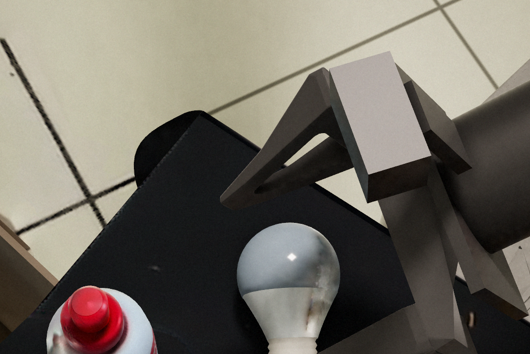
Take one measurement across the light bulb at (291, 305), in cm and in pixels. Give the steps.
True size: about 4.8 cm
Edge pixels: (238, 288), (325, 317)
Apparent size = sqrt((325 - 238)^2 + (317 - 288)^2) = 92 px
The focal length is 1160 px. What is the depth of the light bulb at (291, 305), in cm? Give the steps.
Depth = focal length * true size / apparent size = 1160 * 4.8 / 92 = 60.5 cm
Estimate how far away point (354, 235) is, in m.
0.66
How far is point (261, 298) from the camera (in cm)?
59.5
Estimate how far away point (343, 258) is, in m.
0.65
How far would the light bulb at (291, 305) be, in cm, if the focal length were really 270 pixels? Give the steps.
Depth = focal length * true size / apparent size = 270 * 4.8 / 92 = 14.1 cm
